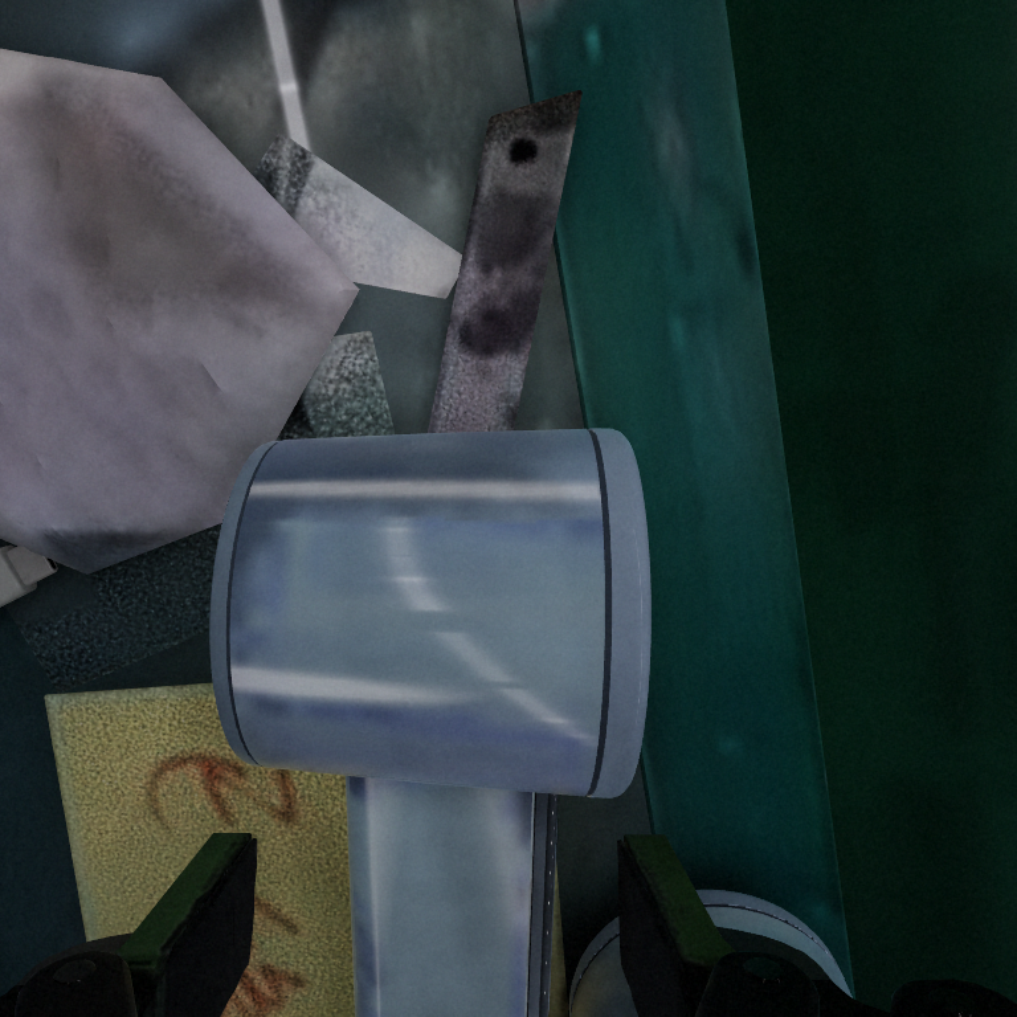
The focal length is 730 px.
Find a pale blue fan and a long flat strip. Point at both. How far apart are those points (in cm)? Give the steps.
Pale blue fan: pixel (502, 660), depth: about 9.5 cm
Long flat strip: pixel (506, 179), depth: about 14.2 cm
Offset in the image plane: about 8.3 cm
Depth offset = 14.2 - 9.5 = 4.7 cm
Total distance = sqrt(offset in the image plane^2 + depth offset^2) = sqrt(8.3^2 + 4.7^2) = 9.5 cm
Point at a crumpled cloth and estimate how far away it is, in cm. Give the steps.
Position in the image: (96, 433)
Opposite edges: (42, 555), (134, 72)
Span in the image = sqrt((134 - 42)^2 + (555 - 72)^2) = 492 px
Actual span: about 9.3 cm
Depth = focal length * actual span / span in the image = 730 * 9.3 / 492 = 13.8 cm
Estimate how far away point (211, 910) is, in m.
0.11
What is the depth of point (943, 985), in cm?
8.3
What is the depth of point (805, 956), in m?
0.10
